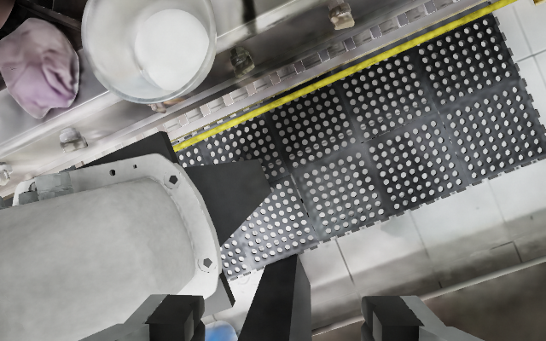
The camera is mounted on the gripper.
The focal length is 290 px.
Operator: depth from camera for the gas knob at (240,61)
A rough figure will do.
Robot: approx. 48 centimeters
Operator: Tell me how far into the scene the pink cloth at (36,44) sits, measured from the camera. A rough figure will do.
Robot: approx. 38 centimeters
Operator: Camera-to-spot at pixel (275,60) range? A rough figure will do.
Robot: approx. 60 centimeters
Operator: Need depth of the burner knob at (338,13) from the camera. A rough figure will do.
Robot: approx. 45 centimeters
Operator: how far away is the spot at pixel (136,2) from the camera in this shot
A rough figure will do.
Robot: approx. 36 centimeters
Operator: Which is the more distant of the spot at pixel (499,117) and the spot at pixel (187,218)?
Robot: the spot at pixel (499,117)
